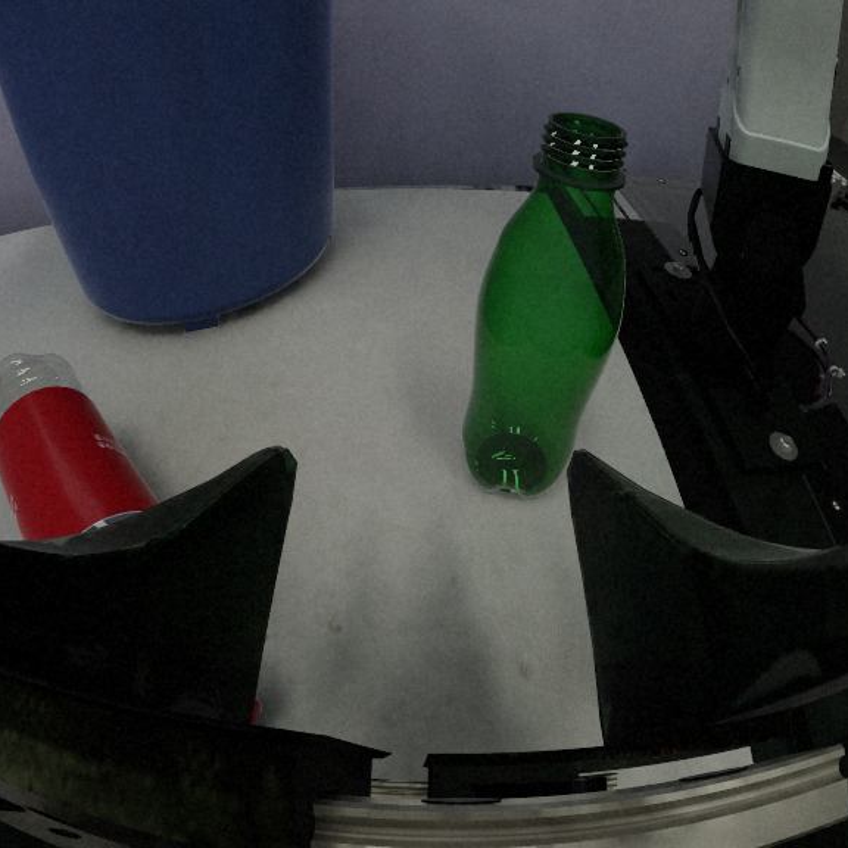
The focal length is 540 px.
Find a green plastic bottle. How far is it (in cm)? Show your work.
Location: (542, 382)
Endpoints: (478, 292), (621, 316)
Apparent span = √((621 - 478)² + (316 - 292)²) = 145 px
Real span ≈ 5.2 cm
Depth = focal length · real span / apparent span = 540 · 5.2 / 145 = 19.4 cm
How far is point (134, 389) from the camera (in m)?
0.302
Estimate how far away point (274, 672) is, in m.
0.202
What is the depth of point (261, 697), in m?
0.195
